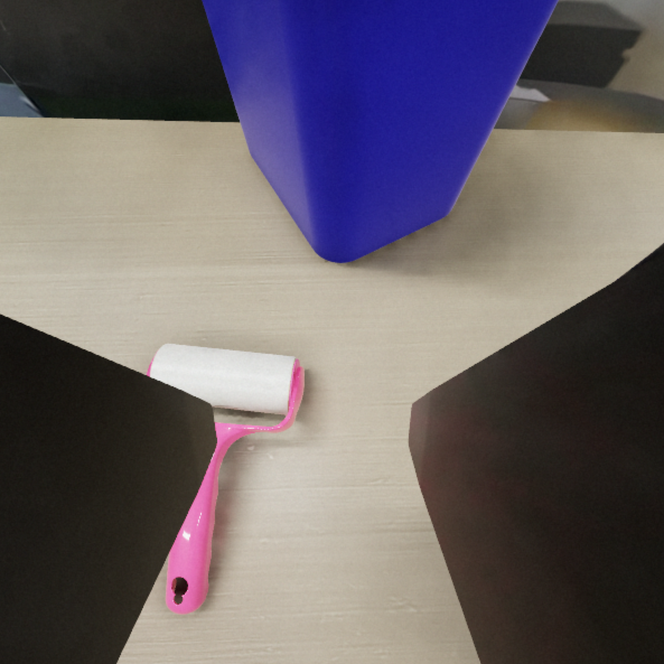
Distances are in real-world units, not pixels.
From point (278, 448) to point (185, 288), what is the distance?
16.5 cm

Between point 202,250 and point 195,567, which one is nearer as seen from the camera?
point 195,567

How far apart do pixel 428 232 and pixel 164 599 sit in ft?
1.169

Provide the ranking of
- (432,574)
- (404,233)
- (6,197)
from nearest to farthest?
(432,574) < (404,233) < (6,197)

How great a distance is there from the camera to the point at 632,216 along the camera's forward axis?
383mm

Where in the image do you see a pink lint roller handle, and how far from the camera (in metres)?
(195, 541), 0.236 metres

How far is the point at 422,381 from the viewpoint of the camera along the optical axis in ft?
1.029

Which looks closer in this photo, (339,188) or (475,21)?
(475,21)

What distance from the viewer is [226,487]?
0.281 meters

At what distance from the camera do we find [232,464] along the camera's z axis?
0.943ft

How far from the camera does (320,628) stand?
246mm

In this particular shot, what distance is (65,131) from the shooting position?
434 mm

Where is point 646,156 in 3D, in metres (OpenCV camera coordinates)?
(0.332, -0.185, 0.417)

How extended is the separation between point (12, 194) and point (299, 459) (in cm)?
39.2

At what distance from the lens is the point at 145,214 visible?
0.385m

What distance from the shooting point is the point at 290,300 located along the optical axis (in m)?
0.345

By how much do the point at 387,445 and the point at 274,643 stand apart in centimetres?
14.3

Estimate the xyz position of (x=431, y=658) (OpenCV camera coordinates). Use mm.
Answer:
(61, 201, 240)
